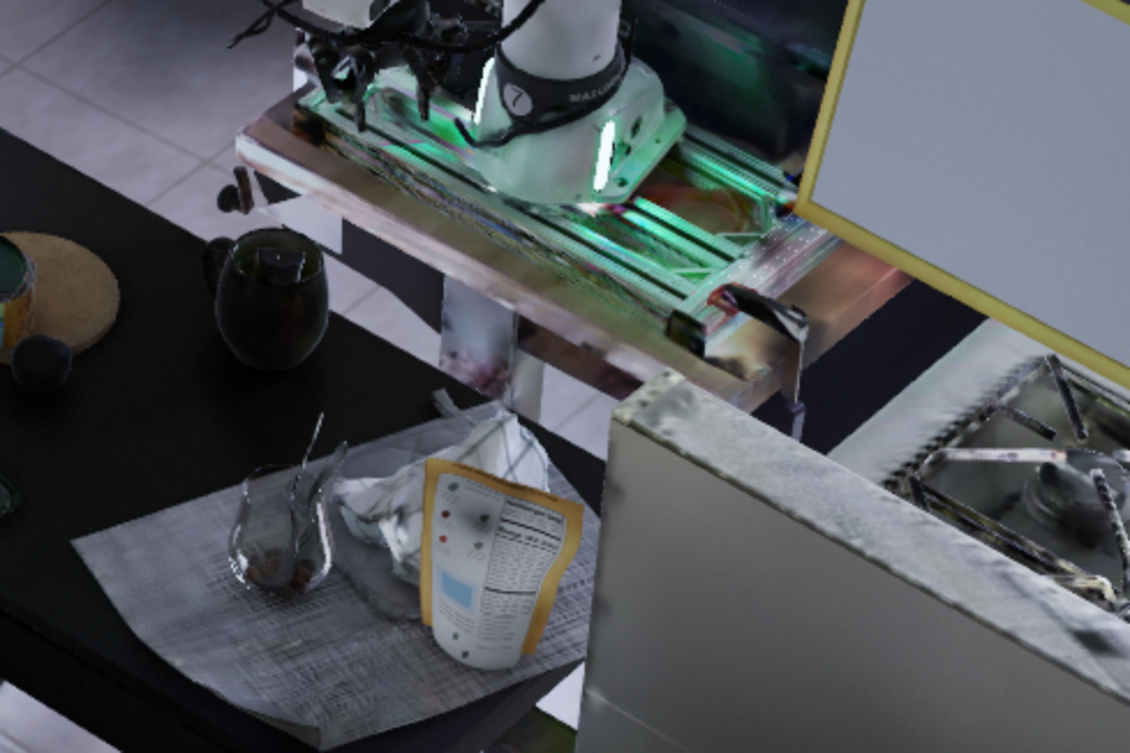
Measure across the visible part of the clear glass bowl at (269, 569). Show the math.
Physical size ≈ 11.7 cm
Opposite edges: (280, 464), (280, 597)
Size in pixels = 597 − 464 = 133 px
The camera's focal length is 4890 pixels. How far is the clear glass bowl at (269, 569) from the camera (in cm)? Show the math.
Distance from the camera = focal length × physical size ÷ size in pixels = 4890 × 11.7 ÷ 133 = 430.2 cm
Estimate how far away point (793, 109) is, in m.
4.776
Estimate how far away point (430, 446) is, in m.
4.452
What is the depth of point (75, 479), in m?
4.420
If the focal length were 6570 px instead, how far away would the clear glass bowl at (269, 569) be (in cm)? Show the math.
Distance from the camera = focal length × physical size ÷ size in pixels = 6570 × 11.7 ÷ 133 = 578.0 cm
